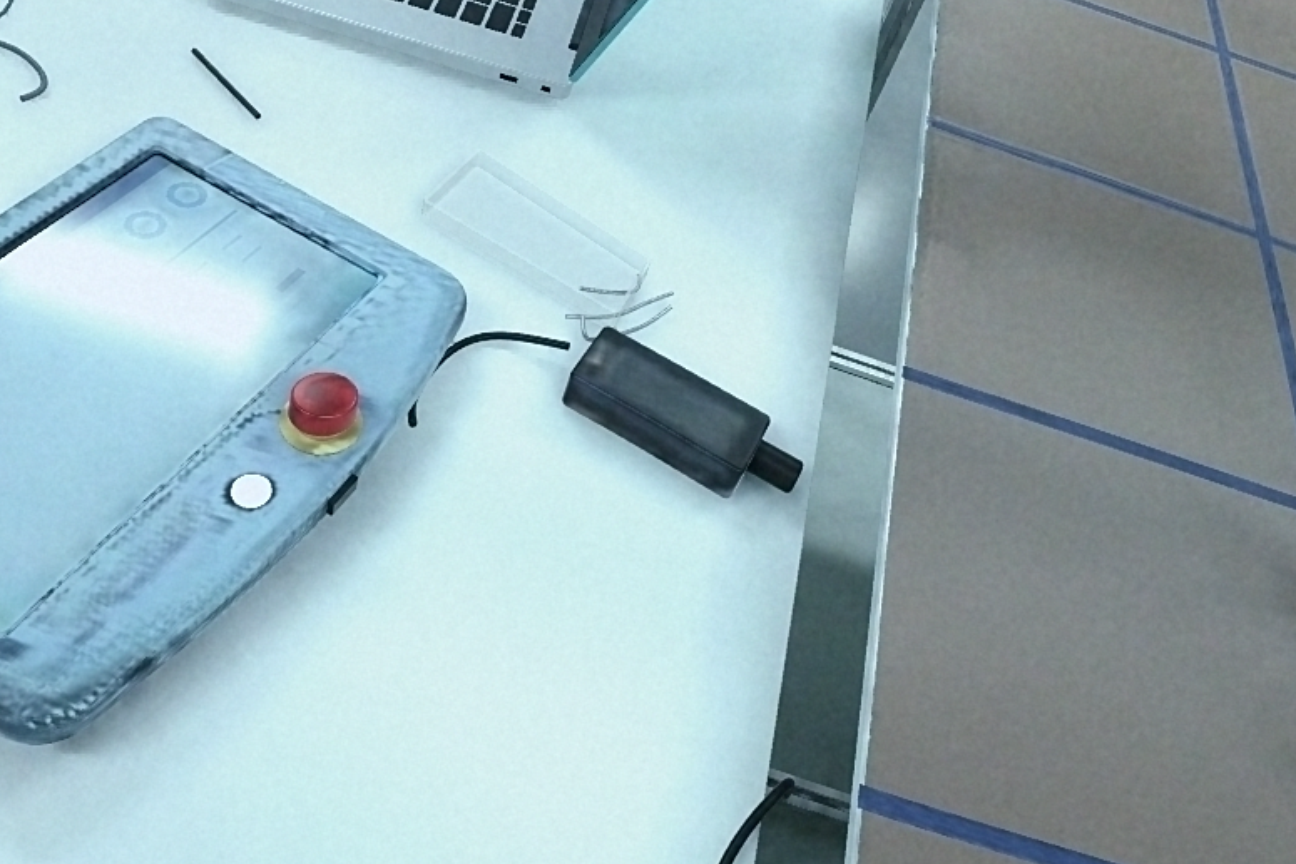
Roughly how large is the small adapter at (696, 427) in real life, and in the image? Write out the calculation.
Real size ~ 13.5 cm
Endpoints: (579, 359), (793, 485)
Size in pixels = sqrt((793 - 579)**2 + (485 - 359)**2) = 248 px
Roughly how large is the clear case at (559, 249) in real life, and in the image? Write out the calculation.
Real size ~ 14.3 cm
Endpoints: (443, 179), (635, 294)
Size in pixels = sqrt((635 - 443)**2 + (294 - 179)**2) = 224 px
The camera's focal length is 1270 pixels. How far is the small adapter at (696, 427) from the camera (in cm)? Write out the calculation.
Distance from the camera = focal length * real size / size in pixels = 1270 * 13.5 / 248 = 69.1 cm
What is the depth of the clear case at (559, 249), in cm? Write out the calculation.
Distance from the camera = focal length * real size / size in pixels = 1270 * 14.3 / 224 = 81.1 cm
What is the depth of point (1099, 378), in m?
0.72
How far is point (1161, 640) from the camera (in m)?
0.60
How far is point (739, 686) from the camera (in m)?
0.62
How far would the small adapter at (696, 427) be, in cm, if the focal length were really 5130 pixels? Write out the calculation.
Distance from the camera = focal length * real size / size in pixels = 5130 * 13.5 / 248 = 279.3 cm
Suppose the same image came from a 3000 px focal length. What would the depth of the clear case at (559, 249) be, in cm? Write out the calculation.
Distance from the camera = focal length * real size / size in pixels = 3000 * 14.3 / 224 = 191.5 cm
